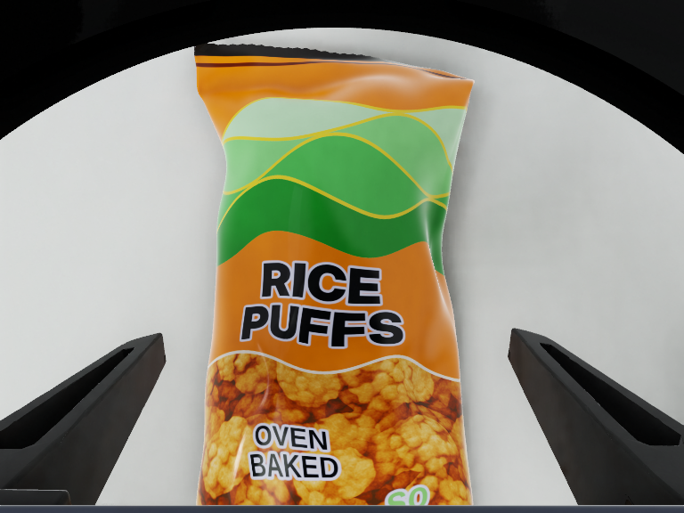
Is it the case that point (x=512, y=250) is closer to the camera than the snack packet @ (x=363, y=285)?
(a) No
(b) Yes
(a)

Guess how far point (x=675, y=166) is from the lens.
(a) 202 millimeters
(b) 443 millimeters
(a)

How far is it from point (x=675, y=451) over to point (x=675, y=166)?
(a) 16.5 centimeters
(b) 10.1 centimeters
(a)

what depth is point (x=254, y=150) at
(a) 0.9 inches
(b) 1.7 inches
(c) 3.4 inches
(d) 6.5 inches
(d)

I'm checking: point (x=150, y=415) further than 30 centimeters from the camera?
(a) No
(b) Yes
(a)

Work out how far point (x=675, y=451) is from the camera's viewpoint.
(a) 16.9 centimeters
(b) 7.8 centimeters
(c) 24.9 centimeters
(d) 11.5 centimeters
(b)

